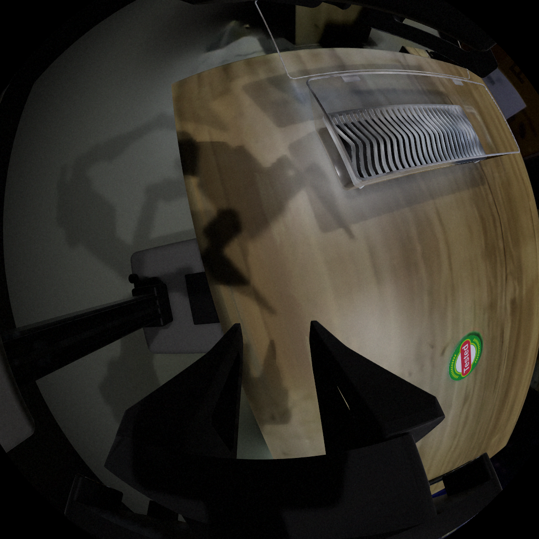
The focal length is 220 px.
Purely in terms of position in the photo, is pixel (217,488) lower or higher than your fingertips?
Lower
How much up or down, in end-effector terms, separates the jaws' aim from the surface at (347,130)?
Up by 12.1 cm
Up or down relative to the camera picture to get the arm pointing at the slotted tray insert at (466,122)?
Up
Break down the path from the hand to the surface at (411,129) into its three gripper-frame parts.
Right by 16.1 cm, up by 14.0 cm and forward by 14.5 cm
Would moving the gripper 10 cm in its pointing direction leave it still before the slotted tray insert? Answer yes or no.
Yes
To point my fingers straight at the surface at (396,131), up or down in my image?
Up
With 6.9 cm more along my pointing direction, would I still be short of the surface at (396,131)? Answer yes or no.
Yes
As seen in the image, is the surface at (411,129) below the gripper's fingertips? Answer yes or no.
No
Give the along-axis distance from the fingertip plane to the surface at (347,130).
14.4 cm
